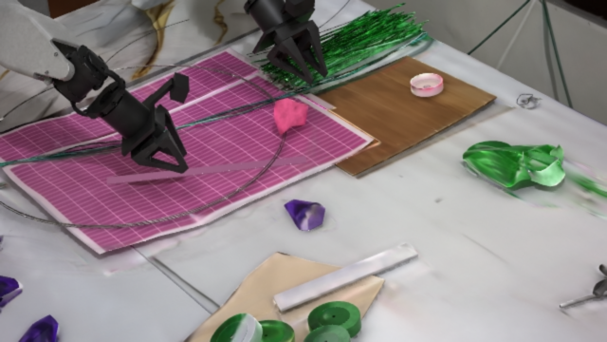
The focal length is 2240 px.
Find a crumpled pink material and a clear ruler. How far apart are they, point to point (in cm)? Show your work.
Crumpled pink material: pixel (284, 115), depth: about 349.3 cm
Clear ruler: pixel (229, 167), depth: about 344.3 cm
Difference in the image plane: about 11.6 cm
Depth difference = 349.3 - 344.3 = 5.0 cm
Distance = sqrt(difference in the image plane^2 + depth difference^2) = sqrt(11.6^2 + 5.0^2) = 12.6 cm
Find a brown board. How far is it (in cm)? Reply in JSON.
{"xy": [363, 96], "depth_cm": 359.7}
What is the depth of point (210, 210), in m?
3.354
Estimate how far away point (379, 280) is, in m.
3.145
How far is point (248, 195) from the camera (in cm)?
337.8
